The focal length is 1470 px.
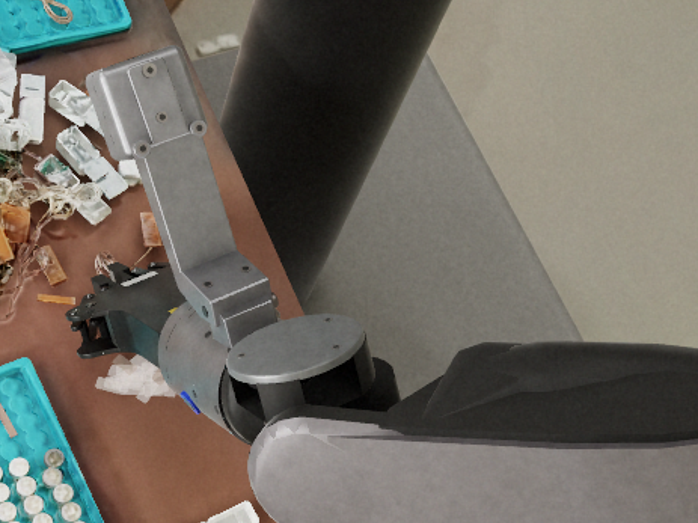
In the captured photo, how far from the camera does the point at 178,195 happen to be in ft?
2.176

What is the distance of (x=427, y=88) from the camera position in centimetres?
154.3

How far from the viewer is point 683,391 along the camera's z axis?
0.555m

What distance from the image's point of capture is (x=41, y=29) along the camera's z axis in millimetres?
927

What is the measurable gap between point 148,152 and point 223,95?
2.753ft

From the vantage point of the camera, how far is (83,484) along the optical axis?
2.629 ft

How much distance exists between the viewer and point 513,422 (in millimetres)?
550

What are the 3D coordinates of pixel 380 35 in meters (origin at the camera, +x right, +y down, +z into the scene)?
(0.020, -0.147, 0.960)

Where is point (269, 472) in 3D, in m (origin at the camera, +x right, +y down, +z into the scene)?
(-0.032, 0.084, 0.583)

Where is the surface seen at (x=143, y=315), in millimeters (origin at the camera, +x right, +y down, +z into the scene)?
(-105, 28, 748)

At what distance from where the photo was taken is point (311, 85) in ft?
3.338

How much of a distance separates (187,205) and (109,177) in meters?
0.233

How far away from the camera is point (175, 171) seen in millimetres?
661

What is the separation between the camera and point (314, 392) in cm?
61.0
